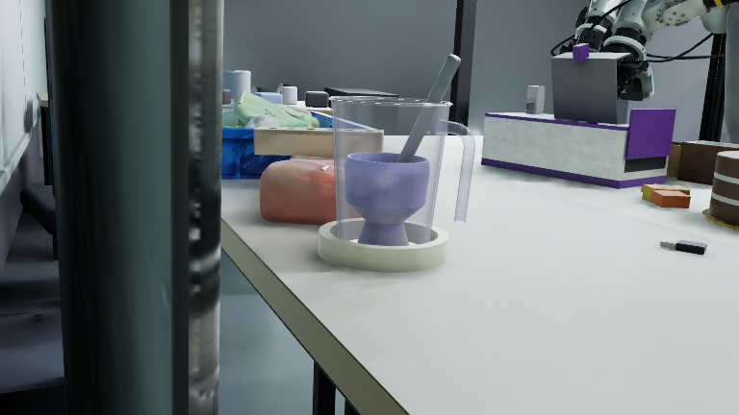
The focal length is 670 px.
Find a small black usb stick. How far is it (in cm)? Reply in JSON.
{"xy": [691, 248], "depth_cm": 54.8}
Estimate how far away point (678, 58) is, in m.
1.284
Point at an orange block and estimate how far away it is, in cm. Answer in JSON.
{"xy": [676, 202], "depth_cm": 74.3}
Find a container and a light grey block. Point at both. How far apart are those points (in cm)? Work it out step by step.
Container: pixel (377, 206), depth ~ 46.0 cm
Light grey block: pixel (534, 104), depth ~ 103.0 cm
Offset in the image plane ~ 29.6 cm
Depth offset = 103.0 - 46.0 = 57.0 cm
Total distance = sqrt(offset in the image plane**2 + depth offset**2) = sqrt(29.6**2 + 57.0**2) = 64.2 cm
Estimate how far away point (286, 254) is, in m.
0.492
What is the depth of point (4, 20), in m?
1.910
